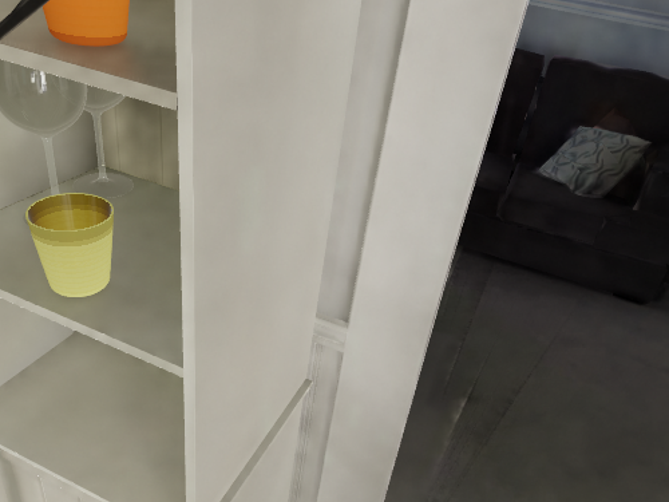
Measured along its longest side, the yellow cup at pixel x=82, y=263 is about 10.5 centimetres.
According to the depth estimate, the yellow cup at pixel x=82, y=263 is 53.6 centimetres from the camera.
